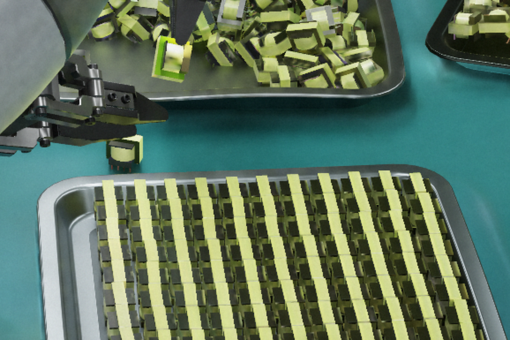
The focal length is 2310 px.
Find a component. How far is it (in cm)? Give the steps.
Location: (166, 61)
Opposite edges: (168, 80), (175, 40)
Size in the image = sqrt((175 - 168)**2 + (80 - 40)**2) = 41 px
Physical size ~ 2.4 cm
Depth = focal length * physical size / size in the image = 2310 * 2.4 / 41 = 135.2 cm
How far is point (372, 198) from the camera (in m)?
1.54
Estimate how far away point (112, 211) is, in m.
1.52
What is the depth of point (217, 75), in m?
1.71
